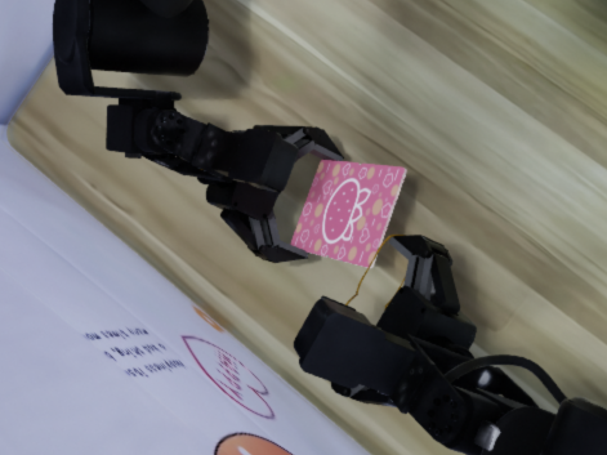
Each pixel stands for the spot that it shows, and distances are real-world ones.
Input: Please determine how far apart the point at (568, 429) and the point at (428, 355) are. A rough figure will do.
Output: It comes to 14 cm.
Input: How far is the point at (156, 8) from where the picture was taken? A rough figure will do.
Output: Close to 73 cm.
Input: Which is farther out, the point at (166, 436) or the point at (23, 48)?
Output: The point at (23, 48).
Input: does the point at (568, 429) sit closer to the lens than the point at (361, 357) does
True or false?
Output: true
